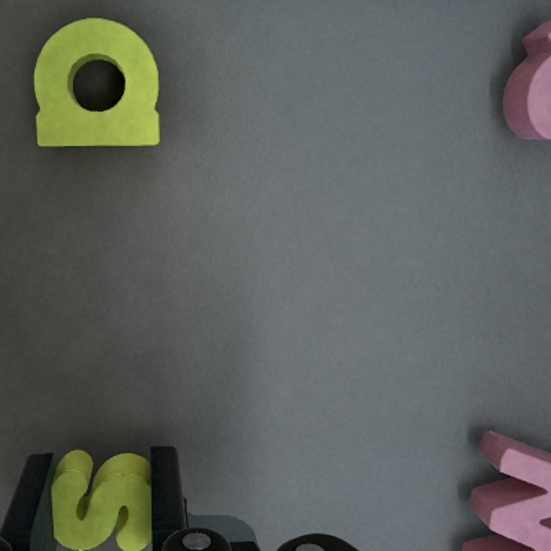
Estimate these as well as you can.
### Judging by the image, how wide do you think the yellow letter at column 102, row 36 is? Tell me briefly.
roughly 2.5 cm

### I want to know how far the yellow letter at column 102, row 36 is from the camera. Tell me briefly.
Close to 14.2 cm.

